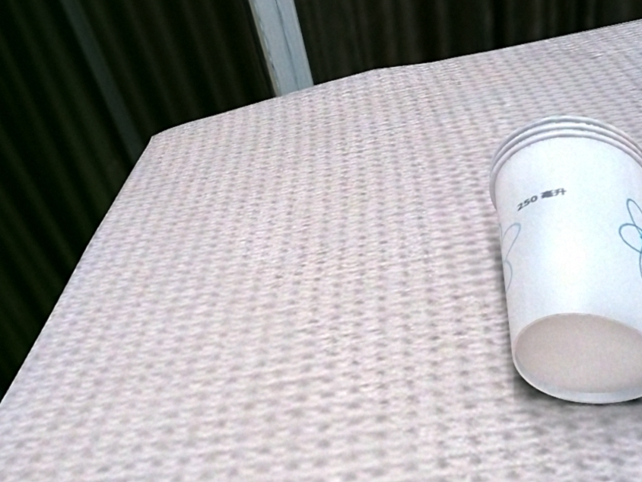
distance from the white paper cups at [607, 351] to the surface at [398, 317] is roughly 10 centimeters
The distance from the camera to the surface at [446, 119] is 43 centimeters.
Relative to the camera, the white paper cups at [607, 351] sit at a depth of 20 centimeters.
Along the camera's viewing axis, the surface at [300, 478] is 22 centimeters out.
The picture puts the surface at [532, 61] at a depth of 47 centimeters.
